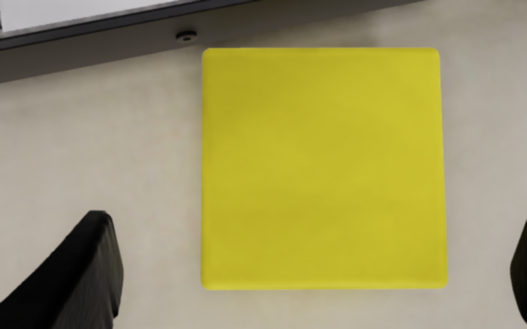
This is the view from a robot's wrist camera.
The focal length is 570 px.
How far am I from point (166, 126), measured at the fingertips?
a. 2 cm b. 5 cm c. 9 cm
Answer: c
Compared with the jaws, is point (215, 136) on the left or the right?
a. right b. left
Answer: b
How far are the fingers' ends from the yellow cube?
Answer: 3 cm
Right or left: which way to slide the gripper toward point (393, 126)?
a. left b. right
Answer: b
Approach-axis distance from fingertips to point (393, 126), please.
a. 2 cm b. 3 cm c. 6 cm d. 4 cm
Answer: a
